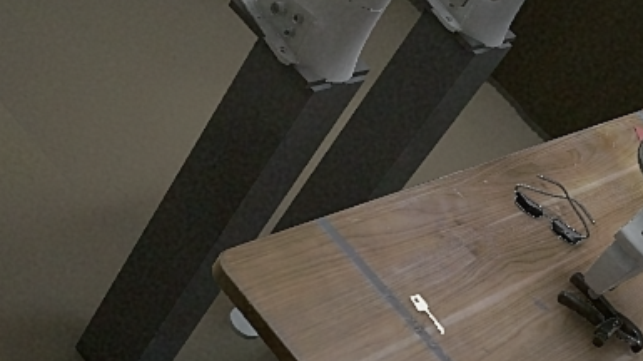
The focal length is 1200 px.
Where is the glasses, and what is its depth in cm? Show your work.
Position in the image: (523, 204)
Endpoints: (522, 183), (589, 232)
Size in the image = √((589 - 522)² + (232 - 183)²) = 83 px
Physical size ≈ 13.5 cm
Distance from the camera = focal length × physical size / size in the image = 1200 × 13.5 / 83 = 195.2 cm
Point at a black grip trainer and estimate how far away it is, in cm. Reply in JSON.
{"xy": [602, 326], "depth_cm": 180.3}
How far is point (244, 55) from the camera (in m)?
3.573
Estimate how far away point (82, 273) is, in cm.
265.0
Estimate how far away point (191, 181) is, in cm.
215.2
